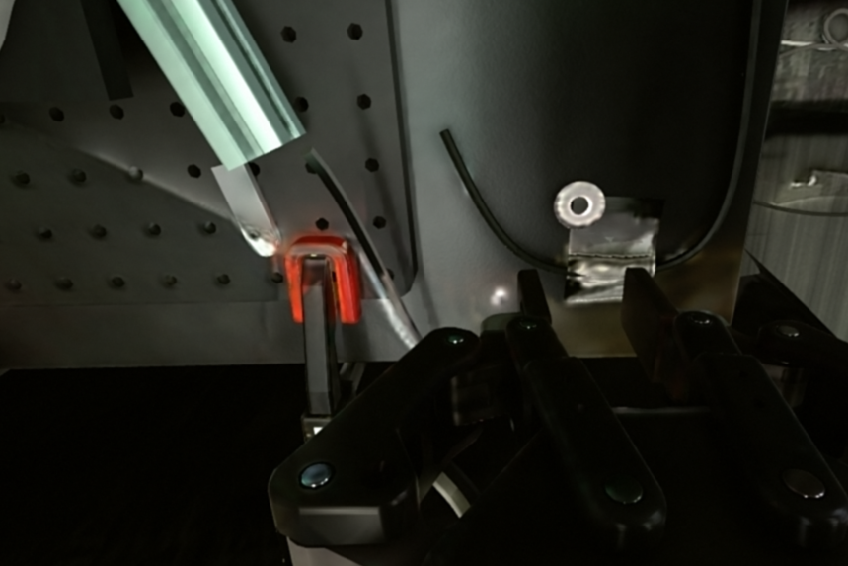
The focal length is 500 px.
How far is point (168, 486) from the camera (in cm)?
35.4
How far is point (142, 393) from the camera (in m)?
0.461
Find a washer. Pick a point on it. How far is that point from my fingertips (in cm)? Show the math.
Where the fingertips would meet: at (579, 293), depth ≈ 17.2 cm
Washer: at (560, 204), depth ≈ 22.4 cm
Ahead = object depth - fingertip depth = 22.4 - 17.2 = 5.2 cm
Right of the fingertips ≈ 0.2 cm
Down from the fingertips ≈ -3.6 cm
Total distance = √(ahead² + right² + down²) = √(5.2² + 0.2² + (-3.6)²) = 6.3 cm
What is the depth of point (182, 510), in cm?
33.4
